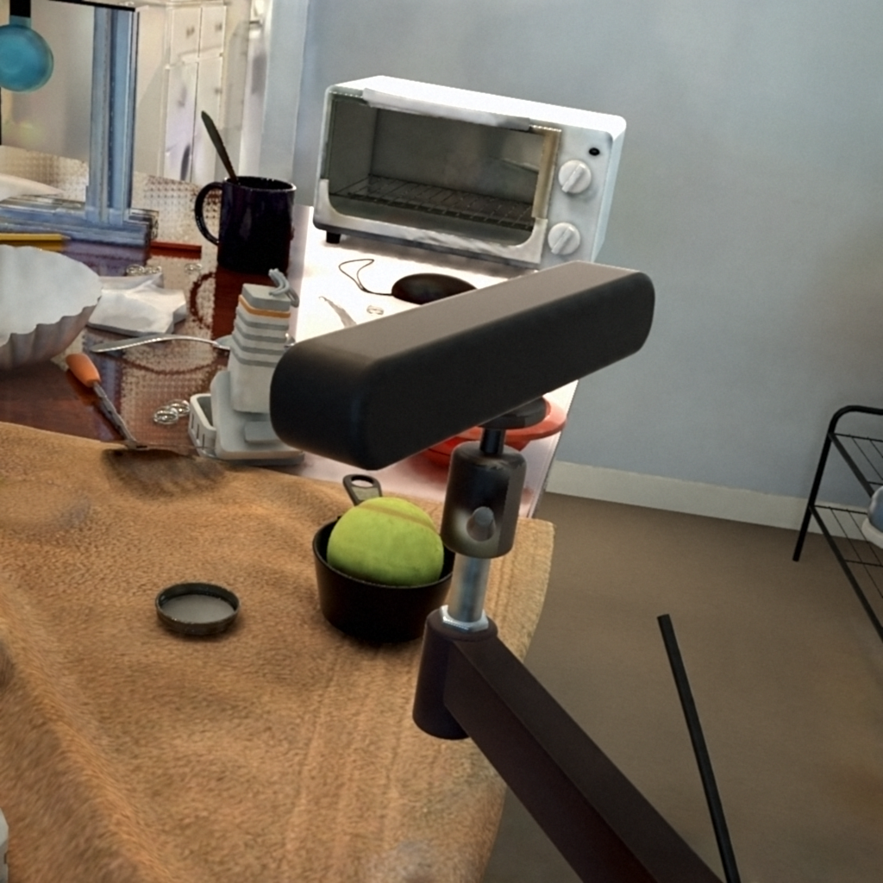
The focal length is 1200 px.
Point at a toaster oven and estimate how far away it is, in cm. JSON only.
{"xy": [454, 202], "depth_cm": 149.3}
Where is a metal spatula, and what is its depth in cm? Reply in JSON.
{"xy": [89, 371], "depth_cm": 95.7}
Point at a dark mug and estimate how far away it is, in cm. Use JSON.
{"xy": [250, 237], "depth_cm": 134.1}
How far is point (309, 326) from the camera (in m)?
1.204
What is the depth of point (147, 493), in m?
0.777
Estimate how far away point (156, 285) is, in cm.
119.8
